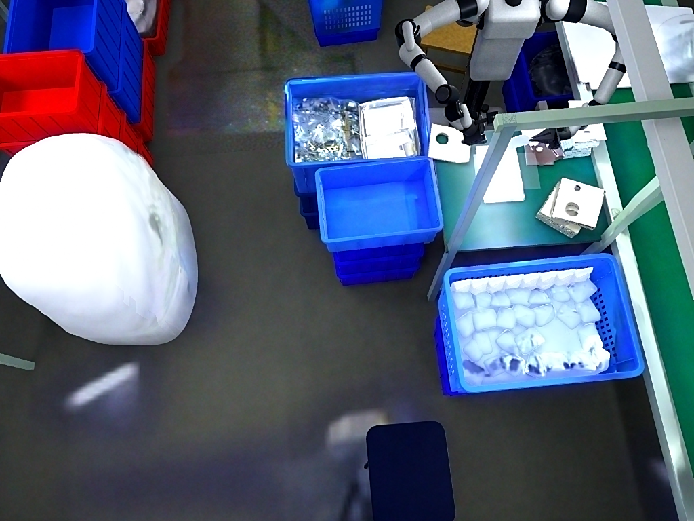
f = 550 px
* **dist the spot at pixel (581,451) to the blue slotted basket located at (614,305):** 0.9 m
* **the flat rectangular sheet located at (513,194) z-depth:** 2.2 m
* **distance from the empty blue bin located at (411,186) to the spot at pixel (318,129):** 0.5 m
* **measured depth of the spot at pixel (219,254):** 3.0 m
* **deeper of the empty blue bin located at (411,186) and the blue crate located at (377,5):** The blue crate
